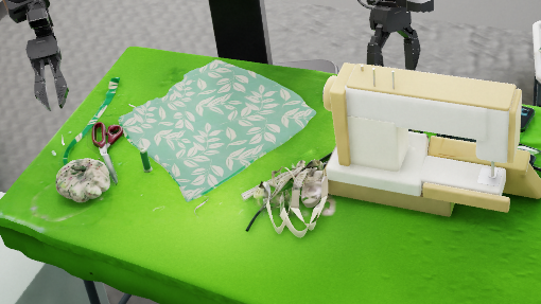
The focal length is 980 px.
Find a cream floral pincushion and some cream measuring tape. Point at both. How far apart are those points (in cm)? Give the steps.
Cream floral pincushion: at (77, 181), depth ~ 226.0 cm
Cream measuring tape: at (313, 196), depth ~ 216.0 cm
Gap in the image plane ~ 53.5 cm
Depth gap = 226.0 - 216.0 = 10.0 cm
Distance = sqrt(gap in the image plane**2 + depth gap**2) = sqrt(53.5**2 + 10.0**2) = 54.4 cm
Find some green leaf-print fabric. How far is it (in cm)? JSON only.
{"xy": [205, 114], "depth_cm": 247.8}
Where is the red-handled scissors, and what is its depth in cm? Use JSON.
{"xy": [114, 137], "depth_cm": 244.3}
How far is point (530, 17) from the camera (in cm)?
392.0
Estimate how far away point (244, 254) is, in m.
2.08
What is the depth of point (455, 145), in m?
2.15
